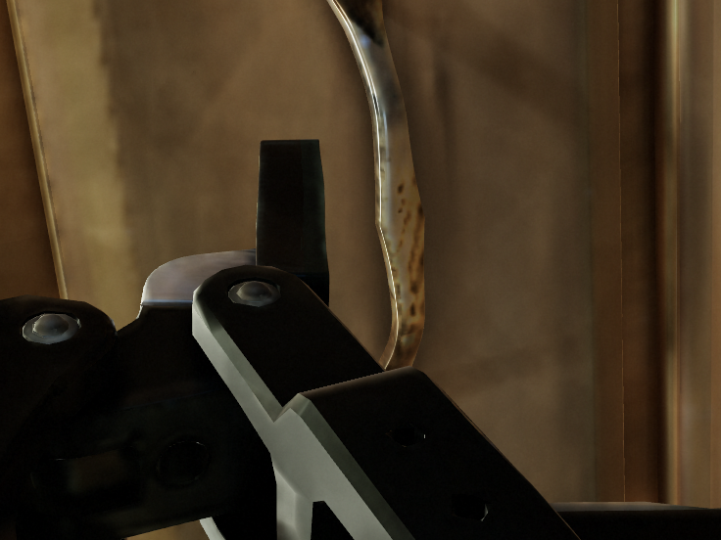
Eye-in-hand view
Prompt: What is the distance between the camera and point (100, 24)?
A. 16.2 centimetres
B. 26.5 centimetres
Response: B.

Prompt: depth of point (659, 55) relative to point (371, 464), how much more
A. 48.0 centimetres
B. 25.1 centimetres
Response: B.

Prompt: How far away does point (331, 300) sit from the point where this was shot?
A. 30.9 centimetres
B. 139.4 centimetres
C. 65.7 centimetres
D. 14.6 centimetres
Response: A.

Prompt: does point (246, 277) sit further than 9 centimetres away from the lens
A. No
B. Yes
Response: B.

